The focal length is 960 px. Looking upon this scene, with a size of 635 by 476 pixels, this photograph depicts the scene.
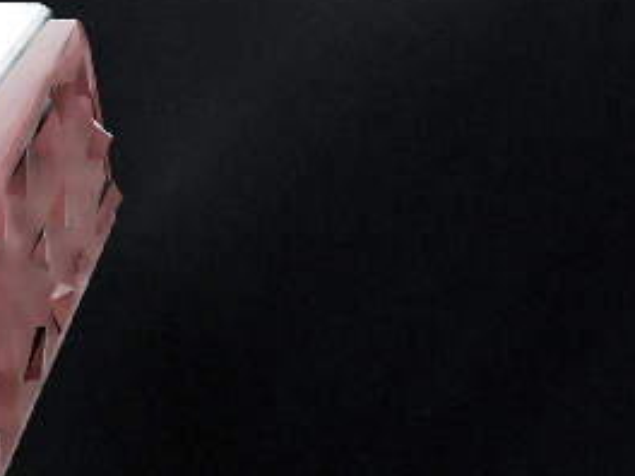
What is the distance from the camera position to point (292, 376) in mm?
81

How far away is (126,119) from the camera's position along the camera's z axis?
9.4 centimetres

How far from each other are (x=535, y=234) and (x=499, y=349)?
0.039 feet

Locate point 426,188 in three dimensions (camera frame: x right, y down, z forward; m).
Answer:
(0.010, -0.005, 0.088)

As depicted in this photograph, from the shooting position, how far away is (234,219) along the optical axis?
88 millimetres

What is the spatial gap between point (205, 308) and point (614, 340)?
0.035 meters

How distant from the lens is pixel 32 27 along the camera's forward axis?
0.067 metres

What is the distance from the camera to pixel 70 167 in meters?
0.066

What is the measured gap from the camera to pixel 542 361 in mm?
80

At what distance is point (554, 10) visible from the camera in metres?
0.097

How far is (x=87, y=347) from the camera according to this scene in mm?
83

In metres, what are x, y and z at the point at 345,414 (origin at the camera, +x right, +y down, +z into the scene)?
(0.002, 0.015, 0.079)

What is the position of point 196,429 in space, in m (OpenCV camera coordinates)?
(-0.010, 0.015, 0.079)

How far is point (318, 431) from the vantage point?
0.078 meters
